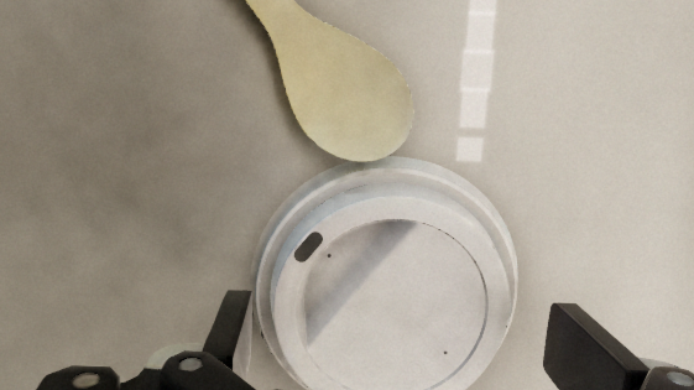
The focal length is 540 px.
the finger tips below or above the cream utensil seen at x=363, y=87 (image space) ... Below.
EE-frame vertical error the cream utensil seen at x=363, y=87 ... 0.067 meters up.
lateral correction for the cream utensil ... 0.009 meters left.
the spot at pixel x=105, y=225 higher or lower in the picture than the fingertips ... Higher.
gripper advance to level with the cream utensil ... 0.018 meters.
